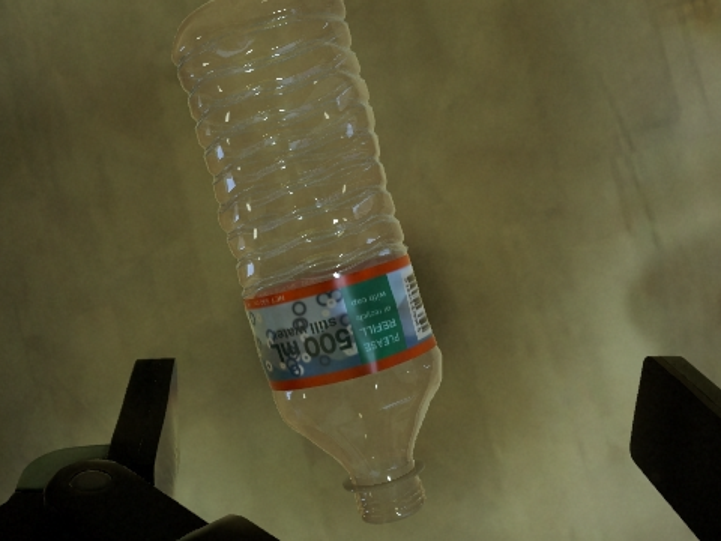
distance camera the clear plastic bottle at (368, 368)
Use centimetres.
29cm
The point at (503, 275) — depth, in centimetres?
34cm
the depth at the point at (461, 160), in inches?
13in
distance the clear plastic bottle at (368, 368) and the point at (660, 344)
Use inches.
4in
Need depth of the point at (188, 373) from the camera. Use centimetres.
37cm
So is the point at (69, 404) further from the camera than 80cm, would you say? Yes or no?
No
